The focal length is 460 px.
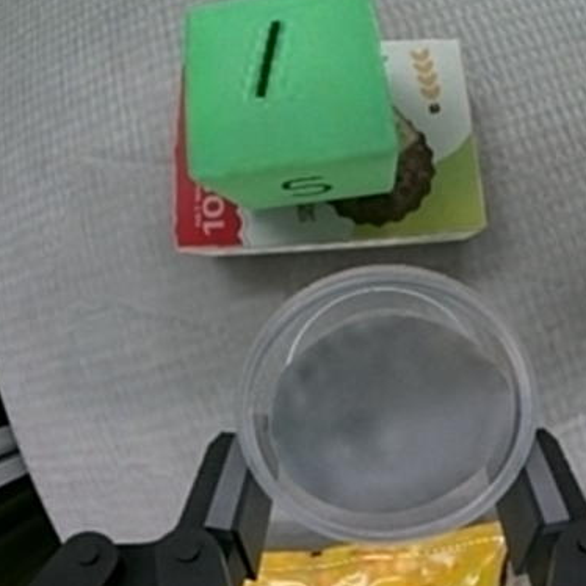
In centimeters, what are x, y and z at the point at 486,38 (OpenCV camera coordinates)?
(11.9, -15.6, 23.6)

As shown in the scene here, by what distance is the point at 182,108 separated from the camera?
221 millimetres

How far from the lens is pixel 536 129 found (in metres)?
0.23

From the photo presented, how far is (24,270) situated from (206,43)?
0.785 feet

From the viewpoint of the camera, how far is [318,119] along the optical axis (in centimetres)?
13.9

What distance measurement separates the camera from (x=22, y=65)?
0.993 ft

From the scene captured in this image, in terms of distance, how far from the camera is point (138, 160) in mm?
281

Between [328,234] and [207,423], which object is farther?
[207,423]

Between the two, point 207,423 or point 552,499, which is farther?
point 207,423

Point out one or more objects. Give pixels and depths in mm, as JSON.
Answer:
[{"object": "green cube", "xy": [293, 93], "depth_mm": 140}]

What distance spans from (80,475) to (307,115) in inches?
11.67

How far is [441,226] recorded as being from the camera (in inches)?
7.80

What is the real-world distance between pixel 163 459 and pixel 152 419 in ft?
0.09

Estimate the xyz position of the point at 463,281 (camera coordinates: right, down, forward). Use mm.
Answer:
(94, -4, 245)

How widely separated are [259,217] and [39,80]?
238 millimetres

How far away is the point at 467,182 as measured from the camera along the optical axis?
19.5cm

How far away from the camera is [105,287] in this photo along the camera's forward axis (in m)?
0.29

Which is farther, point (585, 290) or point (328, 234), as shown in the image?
point (585, 290)
